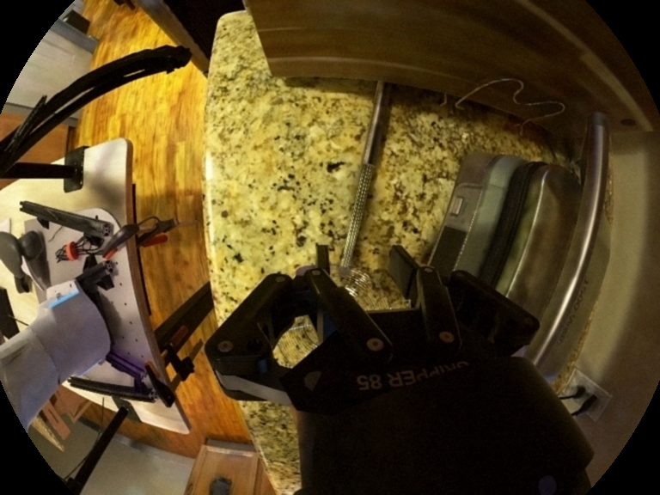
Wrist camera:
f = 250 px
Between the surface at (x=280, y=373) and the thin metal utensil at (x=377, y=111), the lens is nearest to the surface at (x=280, y=373).
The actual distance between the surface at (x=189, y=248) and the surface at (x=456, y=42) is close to 134.0 cm.
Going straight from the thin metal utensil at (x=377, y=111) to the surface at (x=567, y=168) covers 41.1 cm.
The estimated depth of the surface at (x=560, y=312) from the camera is 11.3 cm.
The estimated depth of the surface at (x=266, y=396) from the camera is 7.0 cm.
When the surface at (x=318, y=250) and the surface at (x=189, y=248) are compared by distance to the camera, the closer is the surface at (x=318, y=250).
